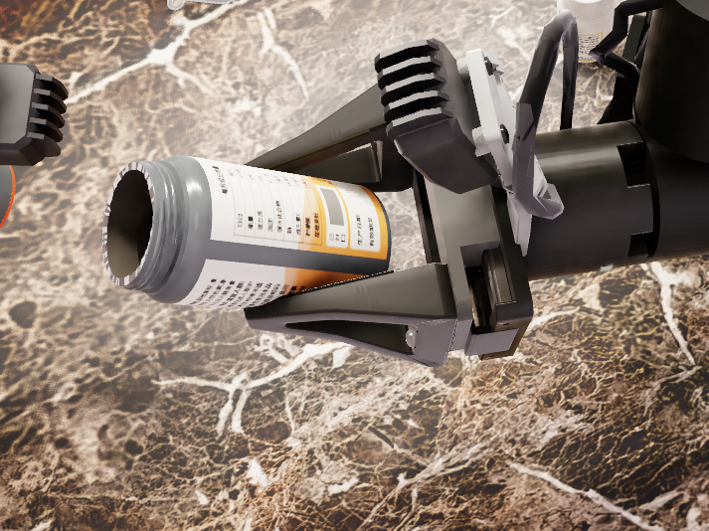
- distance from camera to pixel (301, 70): 60.6 cm
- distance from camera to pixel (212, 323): 56.3 cm
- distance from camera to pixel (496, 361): 52.6 cm
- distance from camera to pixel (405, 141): 28.8 cm
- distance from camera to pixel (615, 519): 49.0 cm
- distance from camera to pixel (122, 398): 55.9 cm
